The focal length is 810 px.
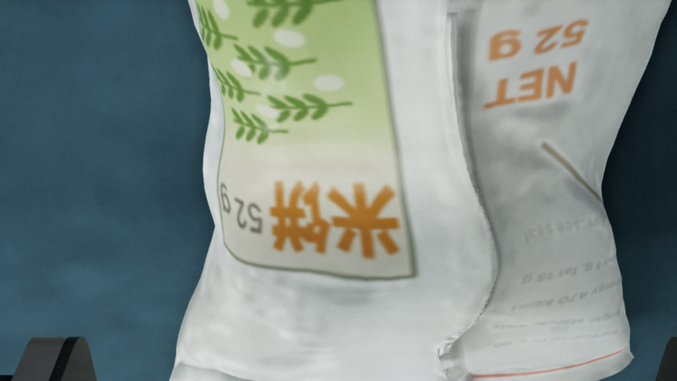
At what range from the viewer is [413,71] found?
128 mm

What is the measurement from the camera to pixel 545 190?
6.03 inches

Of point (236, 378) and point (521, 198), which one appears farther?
point (236, 378)

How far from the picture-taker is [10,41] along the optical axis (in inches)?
6.52

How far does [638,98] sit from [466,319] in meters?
0.061

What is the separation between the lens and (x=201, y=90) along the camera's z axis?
0.172 m

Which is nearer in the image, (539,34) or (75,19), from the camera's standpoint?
(539,34)

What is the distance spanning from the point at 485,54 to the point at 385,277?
46mm

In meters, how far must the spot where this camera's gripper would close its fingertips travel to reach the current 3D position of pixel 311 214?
0.029

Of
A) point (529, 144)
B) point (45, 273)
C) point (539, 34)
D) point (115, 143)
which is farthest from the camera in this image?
point (45, 273)

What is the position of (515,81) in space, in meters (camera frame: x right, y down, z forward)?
(0.029, -0.018, 0.133)

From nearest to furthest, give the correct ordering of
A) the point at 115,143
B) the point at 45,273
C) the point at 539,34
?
1. the point at 539,34
2. the point at 115,143
3. the point at 45,273

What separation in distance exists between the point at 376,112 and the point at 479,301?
45 millimetres

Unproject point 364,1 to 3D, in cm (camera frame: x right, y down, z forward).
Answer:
(0.4, -2.8, 12.1)

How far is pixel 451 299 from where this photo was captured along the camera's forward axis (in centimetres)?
15.4

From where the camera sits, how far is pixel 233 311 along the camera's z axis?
166 mm

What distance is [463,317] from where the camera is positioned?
15.8 cm

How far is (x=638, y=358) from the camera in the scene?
0.710ft

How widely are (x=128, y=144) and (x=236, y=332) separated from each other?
0.160 feet

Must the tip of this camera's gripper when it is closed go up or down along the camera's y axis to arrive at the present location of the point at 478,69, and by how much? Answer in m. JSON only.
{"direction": "up", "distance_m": 0.044}

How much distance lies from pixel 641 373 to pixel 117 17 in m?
0.163

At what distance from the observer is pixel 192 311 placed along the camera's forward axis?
17.3cm

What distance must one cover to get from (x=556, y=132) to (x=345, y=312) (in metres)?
0.052

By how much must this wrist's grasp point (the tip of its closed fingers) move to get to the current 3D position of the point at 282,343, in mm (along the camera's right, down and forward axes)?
(-17, 7, 39)

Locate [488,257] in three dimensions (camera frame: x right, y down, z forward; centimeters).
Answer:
(2.7, 1.2, 14.5)

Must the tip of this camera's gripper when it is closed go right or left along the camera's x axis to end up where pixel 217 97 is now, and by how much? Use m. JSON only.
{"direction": "left", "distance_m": 0.028}
